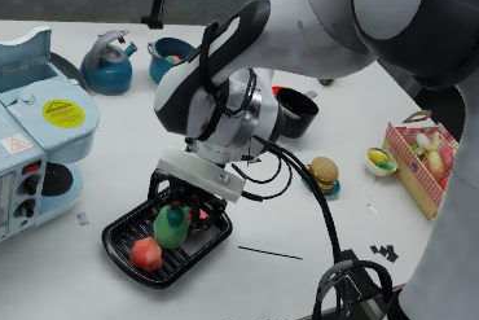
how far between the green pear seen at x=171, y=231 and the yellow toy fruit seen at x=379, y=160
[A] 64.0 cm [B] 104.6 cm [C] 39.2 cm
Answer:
A
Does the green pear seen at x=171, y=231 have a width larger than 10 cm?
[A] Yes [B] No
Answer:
B
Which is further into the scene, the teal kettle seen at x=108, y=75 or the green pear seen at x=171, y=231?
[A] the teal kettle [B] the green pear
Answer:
A
